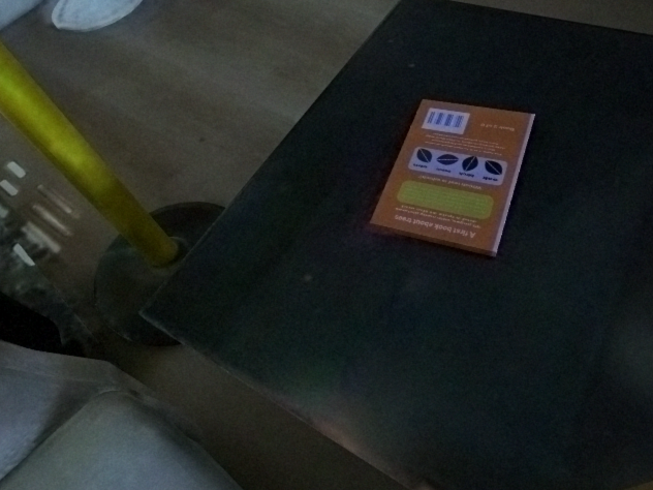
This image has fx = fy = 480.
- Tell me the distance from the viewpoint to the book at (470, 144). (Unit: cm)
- Approx. 54.0 cm
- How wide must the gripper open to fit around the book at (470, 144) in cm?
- Approx. 13.1 cm
